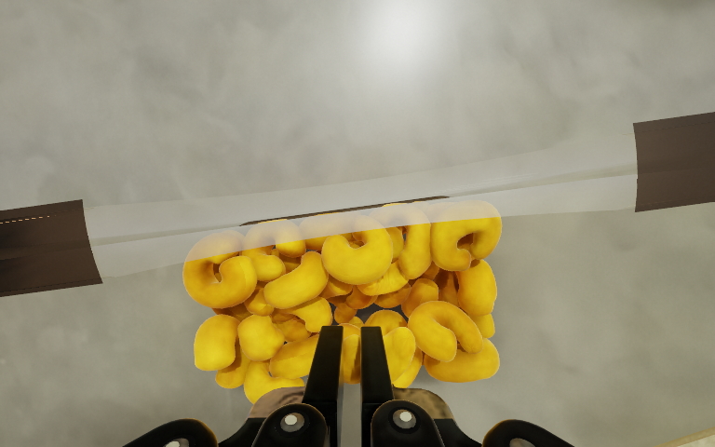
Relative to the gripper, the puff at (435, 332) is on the right.
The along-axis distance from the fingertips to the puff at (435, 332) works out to 2 centimeters.
